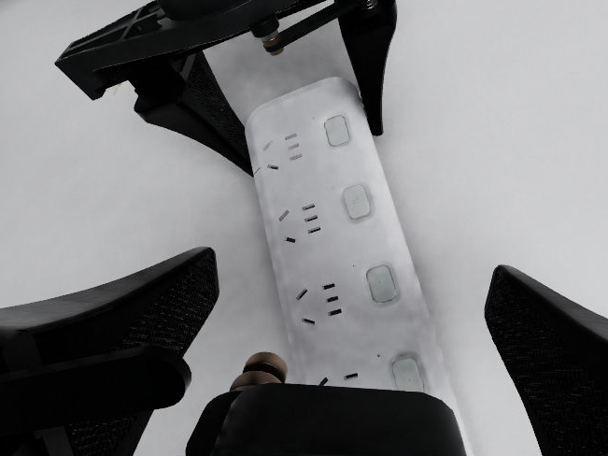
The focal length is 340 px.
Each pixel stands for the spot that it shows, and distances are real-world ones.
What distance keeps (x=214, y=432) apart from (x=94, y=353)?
5.1cm

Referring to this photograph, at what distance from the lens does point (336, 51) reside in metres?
0.22

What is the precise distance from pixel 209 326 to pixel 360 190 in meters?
0.13

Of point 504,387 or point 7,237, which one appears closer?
point 504,387

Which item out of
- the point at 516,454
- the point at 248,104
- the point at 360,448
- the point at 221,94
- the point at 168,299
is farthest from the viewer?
the point at 248,104

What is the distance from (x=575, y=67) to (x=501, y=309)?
0.15 m

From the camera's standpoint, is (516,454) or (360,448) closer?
(360,448)

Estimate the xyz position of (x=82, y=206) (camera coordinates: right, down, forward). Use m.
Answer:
(-0.157, -0.018, 0.282)

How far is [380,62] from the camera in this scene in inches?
5.80

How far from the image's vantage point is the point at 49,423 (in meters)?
0.06

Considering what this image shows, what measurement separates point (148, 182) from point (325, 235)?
152mm

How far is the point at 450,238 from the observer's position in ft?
0.58

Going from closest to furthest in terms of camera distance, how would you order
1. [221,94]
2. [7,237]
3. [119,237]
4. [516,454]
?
1. [516,454]
2. [221,94]
3. [119,237]
4. [7,237]

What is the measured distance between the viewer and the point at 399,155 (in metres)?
0.20

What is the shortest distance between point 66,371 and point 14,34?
423 millimetres

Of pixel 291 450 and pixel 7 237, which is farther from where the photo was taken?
pixel 7 237

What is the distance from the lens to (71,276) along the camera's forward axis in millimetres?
274

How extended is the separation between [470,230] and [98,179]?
26.4cm

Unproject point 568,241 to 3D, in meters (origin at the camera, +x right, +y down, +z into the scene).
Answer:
(0.135, 0.007, 0.156)

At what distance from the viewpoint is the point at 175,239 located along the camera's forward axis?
0.25m

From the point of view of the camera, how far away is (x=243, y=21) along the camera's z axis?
0.12m

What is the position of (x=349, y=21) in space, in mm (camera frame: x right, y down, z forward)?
(19, -81, 129)

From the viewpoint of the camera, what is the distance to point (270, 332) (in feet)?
0.69
